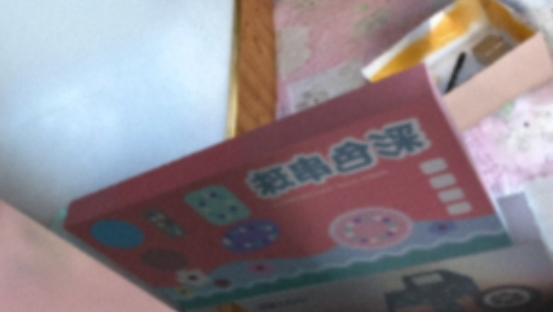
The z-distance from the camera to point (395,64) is 139 cm.
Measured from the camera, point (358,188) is 64 cm away.
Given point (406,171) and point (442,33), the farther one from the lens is point (442,33).
